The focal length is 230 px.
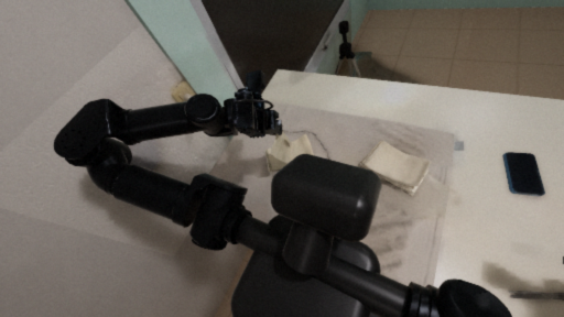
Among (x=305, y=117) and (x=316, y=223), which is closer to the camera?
(x=316, y=223)

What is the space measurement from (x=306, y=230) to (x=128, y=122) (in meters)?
0.452

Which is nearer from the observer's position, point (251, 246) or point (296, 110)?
point (251, 246)

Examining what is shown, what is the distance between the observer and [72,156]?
17.98 inches

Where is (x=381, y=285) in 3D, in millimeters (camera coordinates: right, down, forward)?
(155, 198, 363)

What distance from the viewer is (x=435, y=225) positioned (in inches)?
28.94

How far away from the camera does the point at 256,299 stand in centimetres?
40.5

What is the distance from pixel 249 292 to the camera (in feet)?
1.358

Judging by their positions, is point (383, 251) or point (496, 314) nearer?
point (496, 314)

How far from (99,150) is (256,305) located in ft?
1.420

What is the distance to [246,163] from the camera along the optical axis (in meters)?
1.056

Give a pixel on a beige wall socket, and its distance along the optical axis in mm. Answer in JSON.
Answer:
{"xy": [180, 98], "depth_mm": 935}

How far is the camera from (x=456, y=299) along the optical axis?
30.0 centimetres

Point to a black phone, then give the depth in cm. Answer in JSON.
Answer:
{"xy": [520, 183], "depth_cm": 73.2}

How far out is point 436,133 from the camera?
2.941 ft

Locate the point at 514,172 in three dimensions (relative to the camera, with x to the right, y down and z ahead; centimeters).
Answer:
(75.1, 4.4, 75.3)

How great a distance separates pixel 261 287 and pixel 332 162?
0.254 meters

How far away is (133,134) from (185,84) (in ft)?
1.596

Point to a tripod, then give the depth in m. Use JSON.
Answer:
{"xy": [345, 29], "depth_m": 1.130}

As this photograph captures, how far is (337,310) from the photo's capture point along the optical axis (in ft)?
1.207
